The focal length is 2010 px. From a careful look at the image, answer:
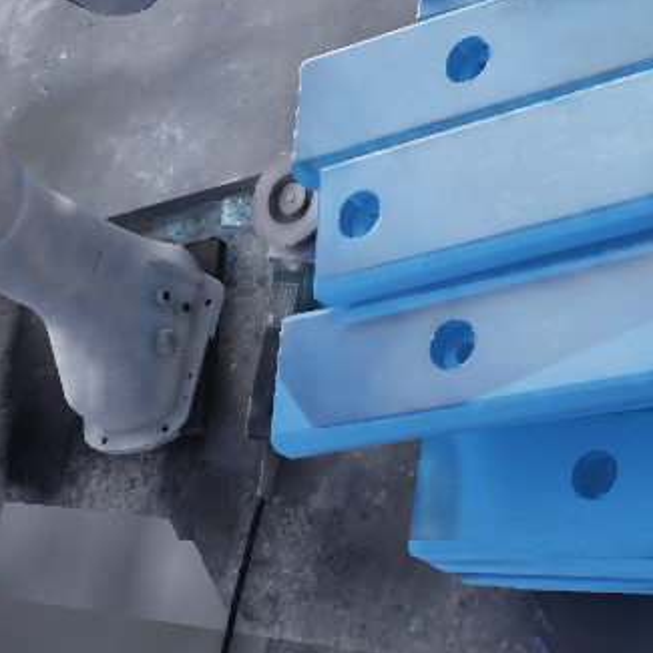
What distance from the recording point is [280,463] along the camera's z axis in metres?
1.91

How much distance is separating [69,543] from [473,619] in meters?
0.51

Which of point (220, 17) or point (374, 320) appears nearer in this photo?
point (374, 320)

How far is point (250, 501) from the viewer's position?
6.295 feet

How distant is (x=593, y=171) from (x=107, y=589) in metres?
0.80

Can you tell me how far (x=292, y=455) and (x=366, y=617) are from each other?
0.941 feet

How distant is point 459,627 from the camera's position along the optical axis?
5.659ft

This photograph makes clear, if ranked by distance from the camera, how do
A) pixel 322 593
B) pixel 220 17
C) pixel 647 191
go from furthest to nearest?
pixel 220 17, pixel 322 593, pixel 647 191

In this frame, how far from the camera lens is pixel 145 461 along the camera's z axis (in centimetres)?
202.1

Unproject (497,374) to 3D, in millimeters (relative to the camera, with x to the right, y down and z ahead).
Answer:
(121, 34, 1435)

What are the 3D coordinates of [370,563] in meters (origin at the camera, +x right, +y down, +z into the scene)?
(0.039, 0.212, 1.805)

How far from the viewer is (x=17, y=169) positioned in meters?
1.75

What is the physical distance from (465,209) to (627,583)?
319 mm

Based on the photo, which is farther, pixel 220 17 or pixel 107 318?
pixel 220 17

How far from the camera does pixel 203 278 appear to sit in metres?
2.01

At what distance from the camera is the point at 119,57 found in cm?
223.6

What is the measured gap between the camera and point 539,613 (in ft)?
5.52
